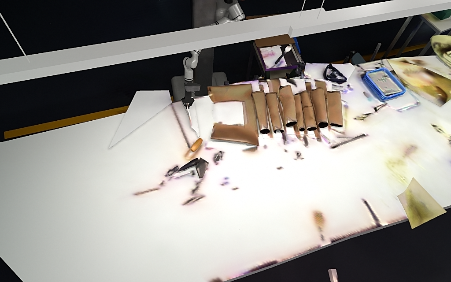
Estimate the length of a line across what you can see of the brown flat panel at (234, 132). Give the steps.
Actual size ≈ 32.3 cm
Opposite edges: (212, 129), (258, 137)
Size in the image = √((258 − 212)² + (137 − 129)²) = 47 px
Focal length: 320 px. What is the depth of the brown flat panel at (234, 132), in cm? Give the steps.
Depth = focal length × actual size / size in the image = 320 × 32.3 / 47 = 219.9 cm
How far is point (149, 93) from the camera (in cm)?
237.1
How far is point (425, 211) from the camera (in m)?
2.023
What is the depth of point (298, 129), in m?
2.294
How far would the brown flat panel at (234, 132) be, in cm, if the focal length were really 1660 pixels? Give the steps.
Depth = focal length × actual size / size in the image = 1660 × 32.3 / 47 = 1140.8 cm
